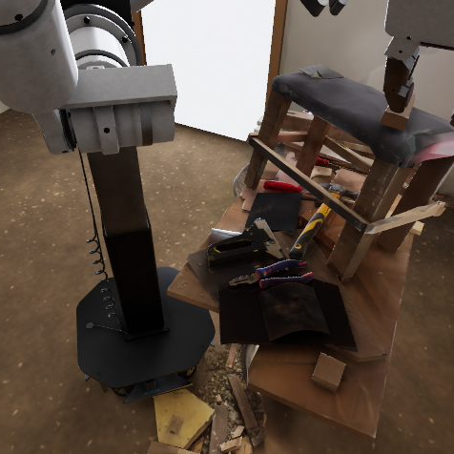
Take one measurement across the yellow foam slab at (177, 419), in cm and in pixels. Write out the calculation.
Physical size ≈ 21.6 cm
Edges: (156, 422), (213, 416)
Apparent size = √((213 − 156)² + (422 − 416)²) = 57 px
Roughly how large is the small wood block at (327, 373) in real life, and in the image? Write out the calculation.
Physical size ≈ 5.0 cm
Edges: (322, 386), (334, 358)
Apparent size = √((334 − 322)² + (386 − 358)²) = 30 px
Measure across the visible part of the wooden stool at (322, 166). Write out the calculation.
Physical size ≈ 44.9 cm
Edges: (249, 134), (431, 215)
Apparent size = √((431 − 249)² + (215 − 134)²) = 199 px
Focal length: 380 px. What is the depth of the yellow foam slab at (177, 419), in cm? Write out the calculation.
Depth = focal length × physical size ÷ apparent size = 380 × 21.6 ÷ 57 = 144.0 cm
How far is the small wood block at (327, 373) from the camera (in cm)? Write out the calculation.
Depth = focal length × physical size ÷ apparent size = 380 × 5.0 ÷ 30 = 63.3 cm
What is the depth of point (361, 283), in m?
0.793
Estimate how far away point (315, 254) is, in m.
0.826
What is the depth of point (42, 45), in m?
0.311
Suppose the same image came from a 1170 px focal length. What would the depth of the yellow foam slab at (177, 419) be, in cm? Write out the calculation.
Depth = focal length × physical size ÷ apparent size = 1170 × 21.6 ÷ 57 = 443.4 cm
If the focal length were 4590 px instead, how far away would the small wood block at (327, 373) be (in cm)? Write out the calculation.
Depth = focal length × physical size ÷ apparent size = 4590 × 5.0 ÷ 30 = 765.0 cm
